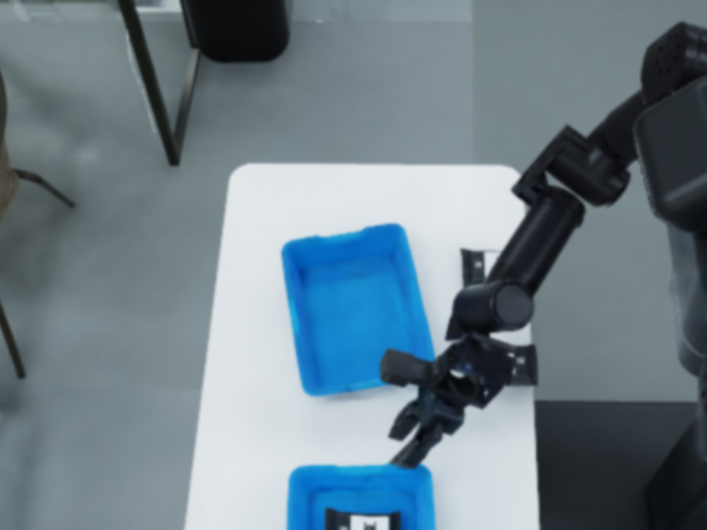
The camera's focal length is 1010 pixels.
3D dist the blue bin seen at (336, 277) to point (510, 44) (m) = 1.53
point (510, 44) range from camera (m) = 3.19
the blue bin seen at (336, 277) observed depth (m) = 1.95
